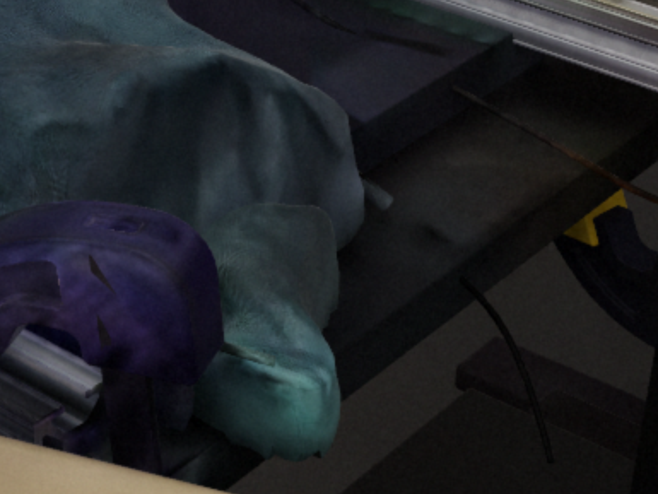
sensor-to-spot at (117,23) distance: 0.55 m
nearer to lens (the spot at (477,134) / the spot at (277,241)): the spot at (277,241)
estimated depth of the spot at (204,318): 0.44 m
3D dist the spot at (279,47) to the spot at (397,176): 0.07 m
